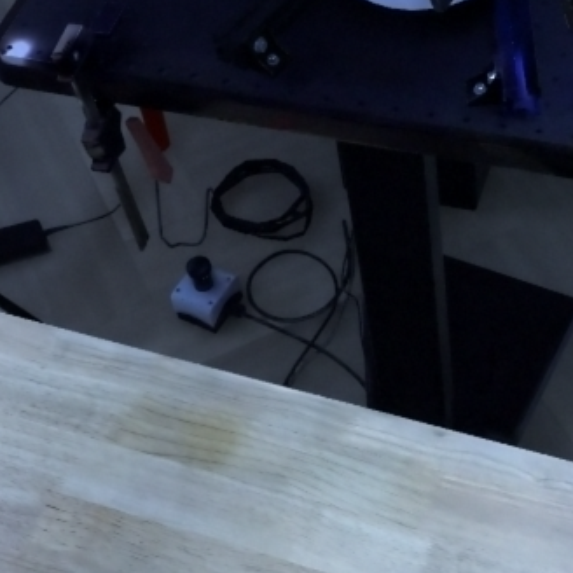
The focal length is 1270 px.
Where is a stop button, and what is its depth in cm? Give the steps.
Position in the image: (210, 285)
Opposite edges: (180, 281), (241, 313)
Size in the image = √((241 - 180)² + (313 - 281)²) = 69 px
Physical size ≈ 10.2 cm
Distance from the camera = focal length × physical size / size in the image = 1270 × 10.2 / 69 = 187.7 cm
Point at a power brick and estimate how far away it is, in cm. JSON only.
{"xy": [11, 240], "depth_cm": 198.9}
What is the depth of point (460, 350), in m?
1.79
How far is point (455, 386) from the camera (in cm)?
175.3
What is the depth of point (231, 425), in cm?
96.8
